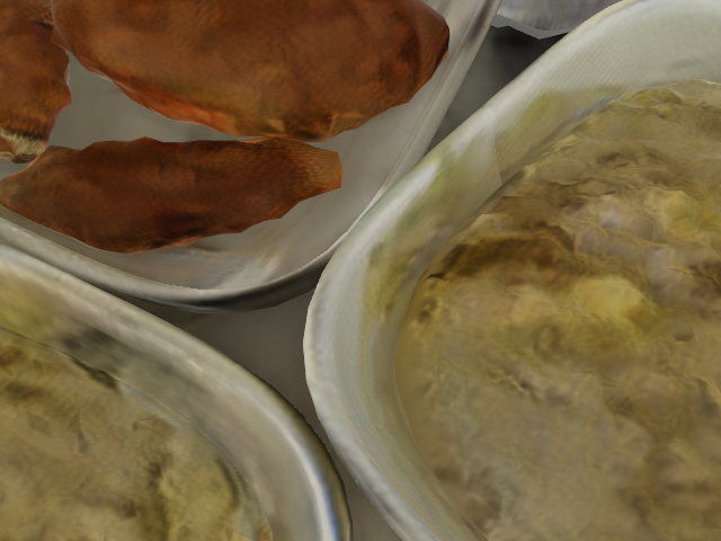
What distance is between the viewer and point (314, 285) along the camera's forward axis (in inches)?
4.90

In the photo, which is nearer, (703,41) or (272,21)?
(272,21)

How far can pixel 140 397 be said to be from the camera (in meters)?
0.133

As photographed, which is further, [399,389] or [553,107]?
[553,107]

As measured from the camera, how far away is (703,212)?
122 mm

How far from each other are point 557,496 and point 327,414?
41mm

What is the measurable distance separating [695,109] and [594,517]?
9.0cm

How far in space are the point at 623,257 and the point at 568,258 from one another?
0.033ft

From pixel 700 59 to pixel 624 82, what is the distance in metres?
0.019

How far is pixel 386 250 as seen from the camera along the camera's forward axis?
135mm

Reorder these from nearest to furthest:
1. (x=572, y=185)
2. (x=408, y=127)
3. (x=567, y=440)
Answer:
(x=567, y=440) < (x=572, y=185) < (x=408, y=127)

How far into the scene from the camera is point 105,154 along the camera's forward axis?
0.150 meters

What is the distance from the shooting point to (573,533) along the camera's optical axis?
4.30 inches

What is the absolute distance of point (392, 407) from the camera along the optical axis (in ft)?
0.448

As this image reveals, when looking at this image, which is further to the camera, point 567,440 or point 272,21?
point 272,21

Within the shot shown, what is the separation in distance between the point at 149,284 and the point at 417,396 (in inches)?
2.18

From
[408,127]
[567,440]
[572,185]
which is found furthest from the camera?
[408,127]

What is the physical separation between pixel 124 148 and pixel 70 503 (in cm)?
8.0

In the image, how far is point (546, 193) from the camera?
0.132 meters

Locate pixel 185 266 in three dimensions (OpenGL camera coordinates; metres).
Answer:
(-0.041, 0.001, -0.154)

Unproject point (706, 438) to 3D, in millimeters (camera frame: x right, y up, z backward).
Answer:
(56, -27, -105)

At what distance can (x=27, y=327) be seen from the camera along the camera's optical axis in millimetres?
142

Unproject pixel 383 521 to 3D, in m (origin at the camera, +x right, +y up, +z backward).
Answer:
(0.005, -0.059, -0.155)
